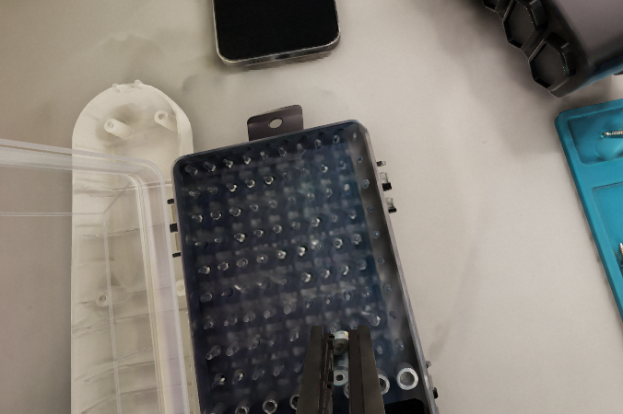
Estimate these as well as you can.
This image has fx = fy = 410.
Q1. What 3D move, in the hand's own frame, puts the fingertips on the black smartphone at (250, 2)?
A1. Left: 0.052 m, up: 0.129 m, forward: 0.132 m.

